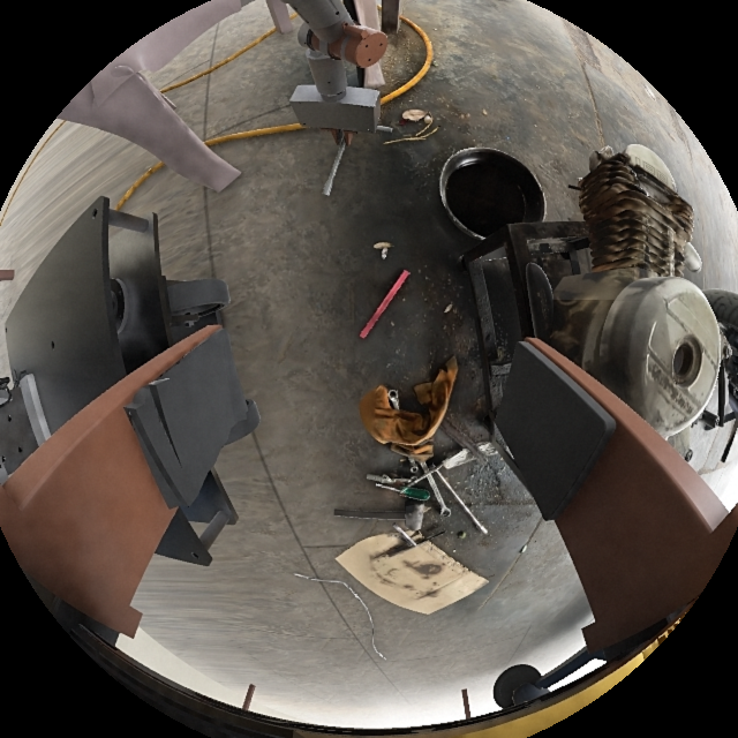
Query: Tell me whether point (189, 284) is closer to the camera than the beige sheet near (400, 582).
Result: yes
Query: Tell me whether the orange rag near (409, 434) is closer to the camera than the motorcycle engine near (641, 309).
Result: no
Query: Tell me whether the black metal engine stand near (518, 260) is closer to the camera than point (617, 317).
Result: no
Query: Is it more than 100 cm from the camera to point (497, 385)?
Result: no
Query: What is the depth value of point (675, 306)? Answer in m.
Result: 0.105 m
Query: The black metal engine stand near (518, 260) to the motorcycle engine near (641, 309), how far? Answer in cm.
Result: 19.0 cm
